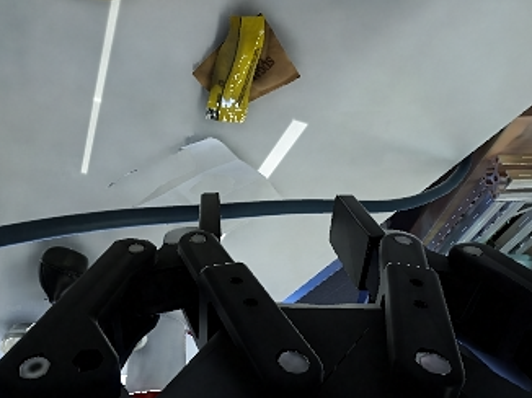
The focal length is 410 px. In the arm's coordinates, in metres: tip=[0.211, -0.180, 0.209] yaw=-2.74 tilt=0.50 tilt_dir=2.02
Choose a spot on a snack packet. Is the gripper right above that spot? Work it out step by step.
Snack packet: pixel (248, 51)
Spot straight below the gripper: (251, 44)
Error right in the image ≈ -0.002 m
Error up in the image ≈ -0.004 m
Image right, in the arm's axes = (cos(yaw), sin(yaw)) = (cos(-2.74), sin(-2.74)) = (-0.920, -0.391)
Image up, in the arm's axes = (-sin(yaw), cos(yaw)) = (0.391, -0.920)
Move = error right × image right + error up × image up = -0.002 × (-0.920, -0.391) + (-0.004) × (0.391, -0.920) = (0.000, 0.004) m
New position = tip + move = (0.211, -0.180) + (0.000, 0.004) = (0.211, -0.176) m
Distance to move = √(0.000² + 0.004²) = 0.004 m
Lined up (within 0.02 m)? 0.004 < 0.02, so yes
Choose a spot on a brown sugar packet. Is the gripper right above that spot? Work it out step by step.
Brown sugar packet: pixel (273, 53)
Spot straight below the gripper: (251, 44)
Error right in the image ≈ 0.016 m
Error up in the image ≈ -0.013 m
Image right, in the arm's axes = (cos(yaw), sin(yaw)) = (cos(-2.74), sin(-2.74)) = (-0.920, -0.391)
Image up, in the arm's axes = (-sin(yaw), cos(yaw)) = (0.391, -0.920)
Move = error right × image right + error up × image up = 0.016 × (-0.920, -0.391) + (-0.013) × (0.391, -0.920) = (-0.020, 0.006) m
New position = tip + move = (0.211, -0.180) + (-0.020, 0.006) = (0.191, -0.174) m
Distance to move = √((-0.020)² + 0.006²) = 0.021 m
Lined up (within 0.02 m)? 0.021 ≥ 0.02, so no
